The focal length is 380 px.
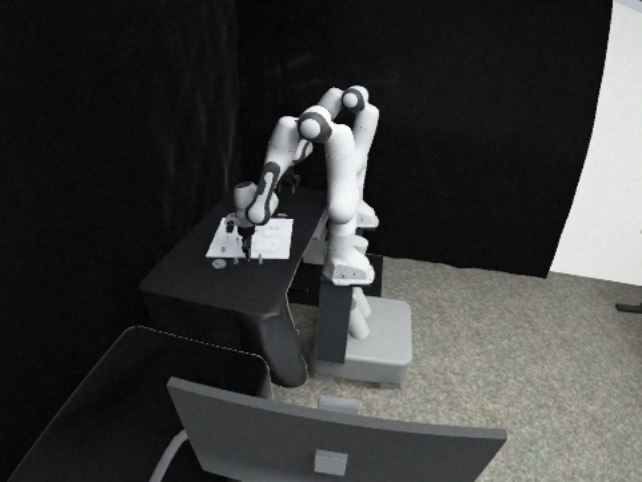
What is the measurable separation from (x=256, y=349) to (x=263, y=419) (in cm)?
85.7

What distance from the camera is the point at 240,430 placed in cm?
60.5

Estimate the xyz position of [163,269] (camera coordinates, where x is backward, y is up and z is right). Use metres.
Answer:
(-1.618, -0.121, -0.706)

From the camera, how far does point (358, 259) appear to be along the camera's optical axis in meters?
1.565

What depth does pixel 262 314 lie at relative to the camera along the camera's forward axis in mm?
1399

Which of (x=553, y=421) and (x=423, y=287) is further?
(x=423, y=287)

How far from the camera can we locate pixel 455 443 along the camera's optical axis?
1.717 feet

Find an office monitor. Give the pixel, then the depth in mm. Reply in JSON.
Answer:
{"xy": [358, 462], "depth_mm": 595}

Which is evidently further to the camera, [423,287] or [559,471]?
[423,287]

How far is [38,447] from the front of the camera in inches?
32.59

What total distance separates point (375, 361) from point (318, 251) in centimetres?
124.9

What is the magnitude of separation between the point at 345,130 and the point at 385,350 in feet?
3.821

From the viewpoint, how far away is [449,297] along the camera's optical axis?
8.917ft

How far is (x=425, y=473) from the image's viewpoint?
1.918 feet

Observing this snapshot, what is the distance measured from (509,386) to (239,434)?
1.930 m

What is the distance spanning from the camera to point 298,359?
1433mm

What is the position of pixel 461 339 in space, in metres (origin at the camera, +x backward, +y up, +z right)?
(-2.329, -0.638, 0.916)

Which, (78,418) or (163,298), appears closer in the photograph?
(78,418)
